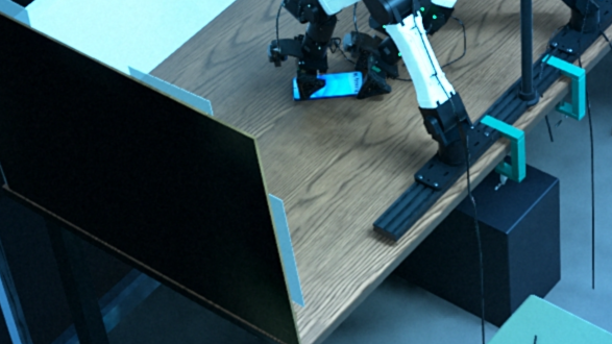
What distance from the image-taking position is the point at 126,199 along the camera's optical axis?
3758 millimetres

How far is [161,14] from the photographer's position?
429.9cm

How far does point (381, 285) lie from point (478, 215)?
45.8 centimetres

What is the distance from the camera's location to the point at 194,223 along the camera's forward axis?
11.908ft

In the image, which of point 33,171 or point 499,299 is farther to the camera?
point 499,299

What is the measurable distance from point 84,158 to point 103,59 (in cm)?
49.3

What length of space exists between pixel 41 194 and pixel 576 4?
48.40 inches

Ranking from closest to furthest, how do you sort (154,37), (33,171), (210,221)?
(210,221) < (33,171) < (154,37)

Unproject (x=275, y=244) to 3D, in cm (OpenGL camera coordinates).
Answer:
(-5.5, -13.3, -346.6)

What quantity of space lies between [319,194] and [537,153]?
123.5cm

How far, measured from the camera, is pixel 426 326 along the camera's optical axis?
468.2cm

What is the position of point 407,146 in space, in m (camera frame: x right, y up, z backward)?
(0.218, 0.055, -4.077)

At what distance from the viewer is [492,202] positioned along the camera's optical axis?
175.64 inches

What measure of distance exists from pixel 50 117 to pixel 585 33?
1240mm

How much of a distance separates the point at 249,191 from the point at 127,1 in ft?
3.09

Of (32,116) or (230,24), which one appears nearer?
(32,116)

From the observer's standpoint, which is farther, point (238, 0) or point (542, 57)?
point (238, 0)

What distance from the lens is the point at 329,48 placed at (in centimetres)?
415.8

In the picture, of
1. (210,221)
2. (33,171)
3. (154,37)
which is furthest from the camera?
(154,37)

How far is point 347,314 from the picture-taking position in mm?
3779

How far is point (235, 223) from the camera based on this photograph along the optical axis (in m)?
3.52

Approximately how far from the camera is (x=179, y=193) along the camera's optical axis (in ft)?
11.76

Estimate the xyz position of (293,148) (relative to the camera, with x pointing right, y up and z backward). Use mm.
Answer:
(-27, 51, -4109)
